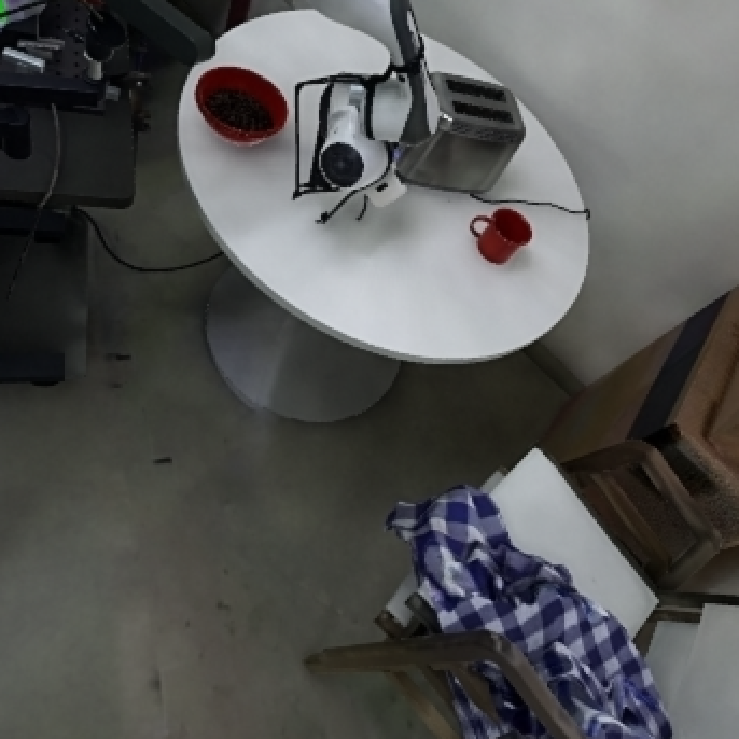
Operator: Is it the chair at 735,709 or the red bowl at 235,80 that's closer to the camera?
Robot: The chair, by the look of it.
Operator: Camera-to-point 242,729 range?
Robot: Looks like 157 cm.
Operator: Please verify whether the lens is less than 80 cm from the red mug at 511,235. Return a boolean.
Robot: False
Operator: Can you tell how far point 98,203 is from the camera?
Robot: Estimated at 104 cm.
